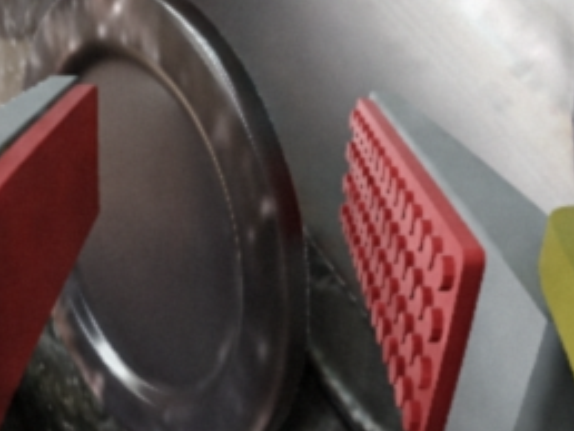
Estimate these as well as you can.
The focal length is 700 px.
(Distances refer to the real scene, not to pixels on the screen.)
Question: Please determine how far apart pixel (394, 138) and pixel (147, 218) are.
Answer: 3.0in

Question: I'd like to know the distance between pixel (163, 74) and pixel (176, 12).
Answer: 0.6in

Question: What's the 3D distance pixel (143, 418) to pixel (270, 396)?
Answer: 2.2in

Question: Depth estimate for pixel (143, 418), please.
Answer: 6.4in

